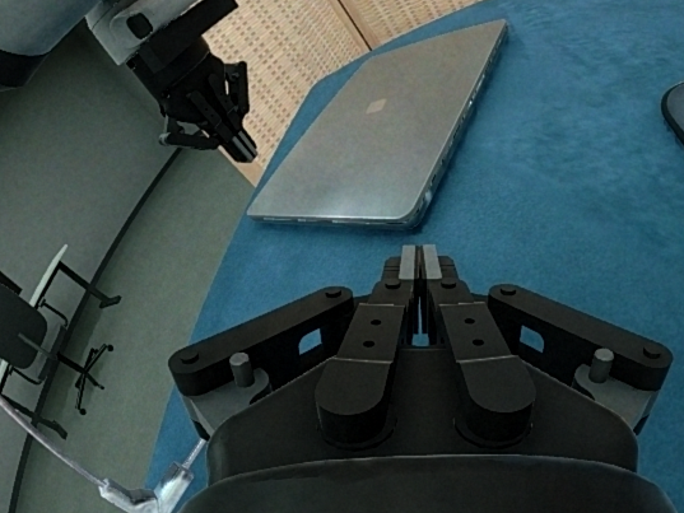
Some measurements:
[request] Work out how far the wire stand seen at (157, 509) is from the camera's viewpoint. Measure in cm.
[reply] 18.0
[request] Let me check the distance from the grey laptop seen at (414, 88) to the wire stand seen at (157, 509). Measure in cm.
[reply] 40.2
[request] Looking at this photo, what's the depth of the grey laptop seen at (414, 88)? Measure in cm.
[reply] 32.3
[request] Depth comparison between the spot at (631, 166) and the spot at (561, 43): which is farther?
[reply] spot at (561, 43)
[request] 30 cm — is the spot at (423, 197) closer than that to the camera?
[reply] Yes.
